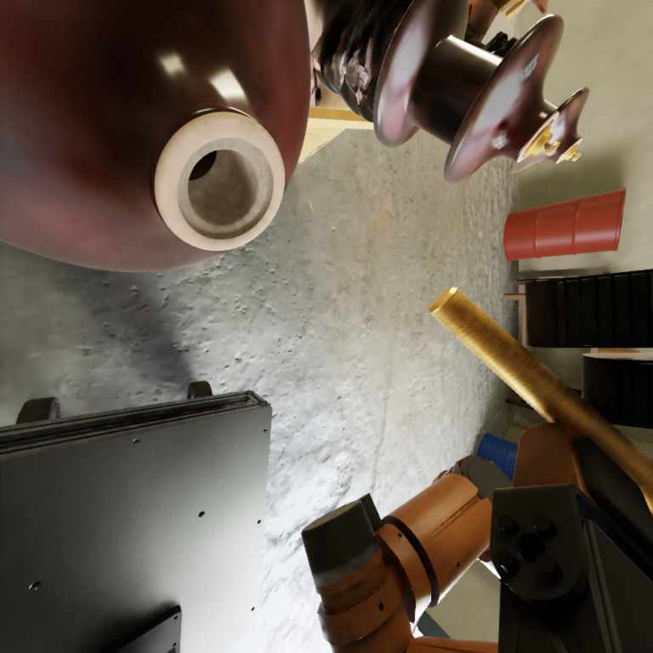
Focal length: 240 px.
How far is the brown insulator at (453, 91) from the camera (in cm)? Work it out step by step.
Actual size ≈ 15.7 cm
Endpoints: (375, 87), (543, 97)
Size in pixels = √((543 − 375)² + (97 − 87)²) = 168 px
Distance = focal length × actual size ÷ size in pixels = 240 × 15.7 ÷ 168 = 22.4 cm
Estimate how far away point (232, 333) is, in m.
0.915
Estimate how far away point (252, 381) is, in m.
0.987
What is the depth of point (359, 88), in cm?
28.7
